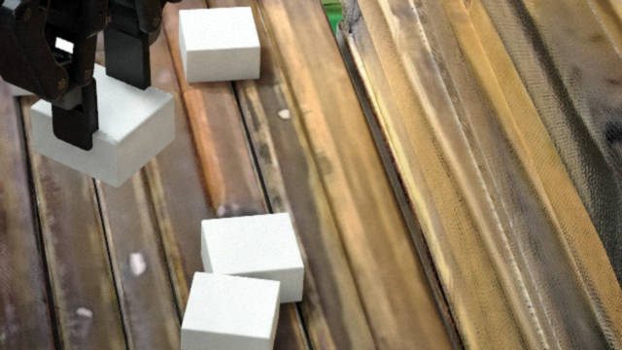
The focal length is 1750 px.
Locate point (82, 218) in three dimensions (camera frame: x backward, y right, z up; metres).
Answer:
(-1.008, -0.132, -0.025)

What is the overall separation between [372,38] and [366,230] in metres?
0.17

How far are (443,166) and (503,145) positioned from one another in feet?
0.29

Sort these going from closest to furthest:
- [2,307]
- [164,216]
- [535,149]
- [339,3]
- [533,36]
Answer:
[533,36] < [535,149] < [2,307] < [164,216] < [339,3]

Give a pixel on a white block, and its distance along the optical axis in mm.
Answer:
[232,36], 1113 mm

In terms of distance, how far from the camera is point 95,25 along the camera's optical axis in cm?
73.6

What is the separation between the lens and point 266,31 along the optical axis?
3.834 feet

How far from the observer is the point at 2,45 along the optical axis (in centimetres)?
71.1

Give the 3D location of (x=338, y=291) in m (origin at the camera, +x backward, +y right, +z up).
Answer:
(-0.971, 0.015, -0.064)

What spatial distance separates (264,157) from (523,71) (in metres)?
0.29

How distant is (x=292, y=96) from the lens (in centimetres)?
111.4

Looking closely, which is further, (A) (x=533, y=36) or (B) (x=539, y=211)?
(B) (x=539, y=211)

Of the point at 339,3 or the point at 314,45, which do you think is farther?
the point at 339,3

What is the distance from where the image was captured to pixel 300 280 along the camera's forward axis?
95.2 cm

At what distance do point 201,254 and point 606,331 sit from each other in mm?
270

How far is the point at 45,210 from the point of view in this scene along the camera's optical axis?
1014 mm

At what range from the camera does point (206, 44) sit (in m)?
1.10

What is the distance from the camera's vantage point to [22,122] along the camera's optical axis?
1.08 m
